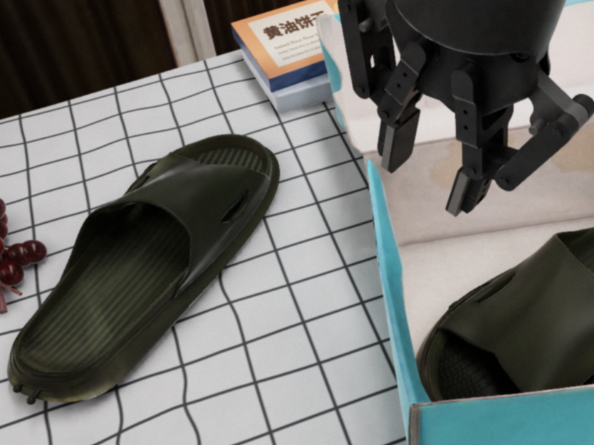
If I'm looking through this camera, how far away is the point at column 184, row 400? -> ~0.530 m
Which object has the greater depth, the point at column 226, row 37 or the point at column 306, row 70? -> The point at column 226, row 37
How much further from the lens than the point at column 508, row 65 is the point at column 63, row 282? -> ~0.268 m
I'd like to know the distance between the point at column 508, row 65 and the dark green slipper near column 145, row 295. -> ~0.356 m
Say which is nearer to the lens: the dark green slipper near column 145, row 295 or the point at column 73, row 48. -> The dark green slipper near column 145, row 295
